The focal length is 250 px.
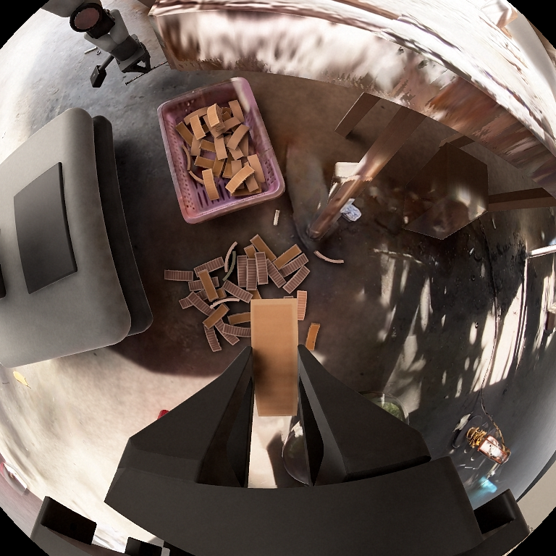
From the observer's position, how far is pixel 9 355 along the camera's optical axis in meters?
0.30

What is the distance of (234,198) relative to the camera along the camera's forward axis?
50.4cm

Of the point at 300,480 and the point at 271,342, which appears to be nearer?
the point at 271,342

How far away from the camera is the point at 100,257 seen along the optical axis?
1.093ft

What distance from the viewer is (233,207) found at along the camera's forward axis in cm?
45.3

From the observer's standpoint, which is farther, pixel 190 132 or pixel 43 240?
pixel 190 132

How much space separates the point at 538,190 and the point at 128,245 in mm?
849

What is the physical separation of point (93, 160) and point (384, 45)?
48.7 centimetres

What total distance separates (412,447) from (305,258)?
503mm

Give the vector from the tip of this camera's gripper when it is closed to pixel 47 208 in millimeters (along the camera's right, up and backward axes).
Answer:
(-389, 154, -165)

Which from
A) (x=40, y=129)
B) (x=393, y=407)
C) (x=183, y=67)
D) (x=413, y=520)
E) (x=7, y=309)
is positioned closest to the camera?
(x=413, y=520)

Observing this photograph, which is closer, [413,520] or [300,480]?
[413,520]

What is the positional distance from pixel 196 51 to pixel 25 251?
47.6 centimetres

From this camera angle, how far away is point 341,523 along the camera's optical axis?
0.03 meters

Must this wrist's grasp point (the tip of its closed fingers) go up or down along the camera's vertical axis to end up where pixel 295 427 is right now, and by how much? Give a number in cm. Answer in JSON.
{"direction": "down", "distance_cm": 36.8}

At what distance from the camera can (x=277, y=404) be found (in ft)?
0.38

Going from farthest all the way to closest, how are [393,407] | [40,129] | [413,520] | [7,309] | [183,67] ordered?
[393,407] > [7,309] > [40,129] > [183,67] > [413,520]

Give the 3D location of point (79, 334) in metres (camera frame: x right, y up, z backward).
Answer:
(-0.335, -0.095, -0.318)

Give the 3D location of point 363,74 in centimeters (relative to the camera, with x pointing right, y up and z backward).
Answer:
(3.7, 8.9, -7.9)

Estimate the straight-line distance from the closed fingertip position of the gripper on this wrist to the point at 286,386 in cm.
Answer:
1.7

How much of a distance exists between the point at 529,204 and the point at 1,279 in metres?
1.11

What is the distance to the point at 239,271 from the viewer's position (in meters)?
0.51

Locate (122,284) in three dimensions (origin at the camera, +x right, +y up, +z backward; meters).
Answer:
(-0.290, -0.013, -0.401)

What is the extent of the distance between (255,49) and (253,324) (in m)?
0.12

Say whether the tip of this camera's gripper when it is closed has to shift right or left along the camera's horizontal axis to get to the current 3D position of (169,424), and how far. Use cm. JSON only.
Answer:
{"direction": "left", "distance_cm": 2.4}

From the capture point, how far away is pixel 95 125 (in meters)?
0.35

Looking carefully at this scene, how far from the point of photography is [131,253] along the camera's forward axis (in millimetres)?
434
